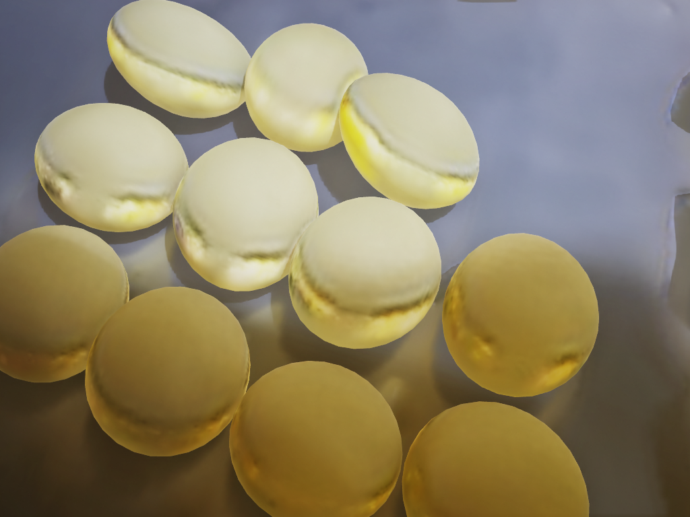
Prompt: Calculate the distance from the point at x=209, y=181 to the small dough ball at x=100, y=157. Tell me briefly.
Response: That's roughly 0.034 m.

Prompt: Is the small dough ball at x=100, y=157 more than 0.3 m from where the picture was taken?
Response: Nope

Prompt: checking depth order, the point at x=448, y=483 or the point at x=158, y=44 nearer the camera? Tell me briefly.
Response: The point at x=448, y=483 is closer.

Prompt: Has the point at x=209, y=181 got more than 0.1 m of space between it and the camera?
Response: Yep

